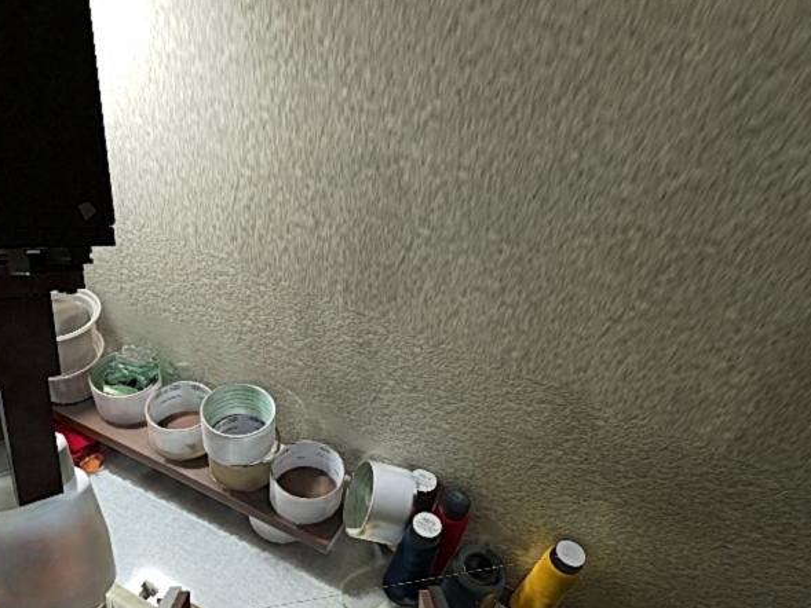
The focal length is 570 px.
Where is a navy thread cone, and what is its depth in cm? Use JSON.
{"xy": [423, 530], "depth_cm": 57.0}
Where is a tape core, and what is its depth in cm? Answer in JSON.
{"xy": [243, 402], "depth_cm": 66.6}
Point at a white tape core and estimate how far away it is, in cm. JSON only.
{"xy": [379, 493], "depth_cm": 58.0}
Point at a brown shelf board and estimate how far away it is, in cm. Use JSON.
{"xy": [128, 435], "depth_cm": 69.6}
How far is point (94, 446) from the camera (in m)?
0.73
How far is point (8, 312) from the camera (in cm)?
19.8
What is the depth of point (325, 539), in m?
0.62
